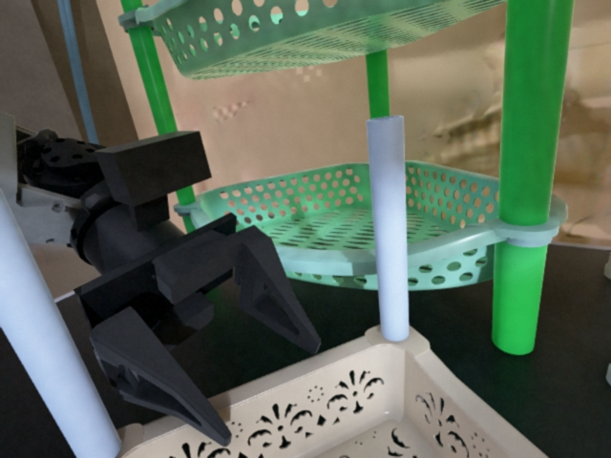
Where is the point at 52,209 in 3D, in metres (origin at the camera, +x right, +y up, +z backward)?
(-0.167, 0.013, -0.218)

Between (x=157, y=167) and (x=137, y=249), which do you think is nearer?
(x=157, y=167)

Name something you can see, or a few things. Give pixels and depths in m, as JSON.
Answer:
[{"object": "green corner rack", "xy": [532, 88], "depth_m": 0.189}]

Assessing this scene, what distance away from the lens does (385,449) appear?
0.20 meters

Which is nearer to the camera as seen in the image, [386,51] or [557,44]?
[557,44]

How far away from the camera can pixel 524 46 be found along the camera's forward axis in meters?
0.18

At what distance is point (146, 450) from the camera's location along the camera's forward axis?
6.63 inches

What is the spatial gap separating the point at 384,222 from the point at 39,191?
218 mm

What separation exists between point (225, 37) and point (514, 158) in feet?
0.76

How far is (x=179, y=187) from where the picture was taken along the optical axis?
160mm

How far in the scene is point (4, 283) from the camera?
4.76 inches

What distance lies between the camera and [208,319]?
23.4 cm

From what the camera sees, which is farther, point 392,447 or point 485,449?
point 392,447

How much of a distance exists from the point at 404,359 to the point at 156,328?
0.509ft

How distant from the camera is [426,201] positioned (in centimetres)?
43.1

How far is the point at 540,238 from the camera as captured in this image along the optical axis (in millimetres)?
209

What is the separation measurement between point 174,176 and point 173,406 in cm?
11.8

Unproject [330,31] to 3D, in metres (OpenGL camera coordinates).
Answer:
(0.019, 0.152, -0.255)
